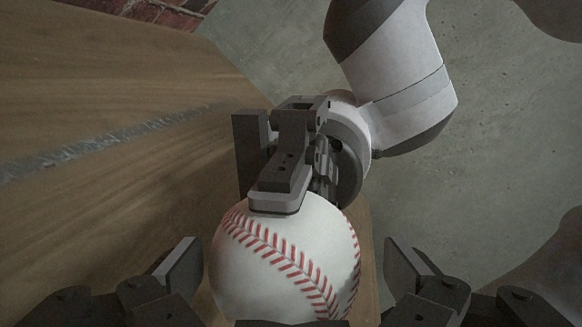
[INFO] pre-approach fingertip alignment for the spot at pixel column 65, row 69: left 28 cm, up 12 cm
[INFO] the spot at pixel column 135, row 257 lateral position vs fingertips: left 14 cm
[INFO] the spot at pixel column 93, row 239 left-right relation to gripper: left
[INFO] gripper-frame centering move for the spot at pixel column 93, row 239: left 17 cm, down 4 cm
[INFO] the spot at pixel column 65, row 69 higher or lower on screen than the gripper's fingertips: higher
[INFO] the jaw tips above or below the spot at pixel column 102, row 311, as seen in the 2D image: above
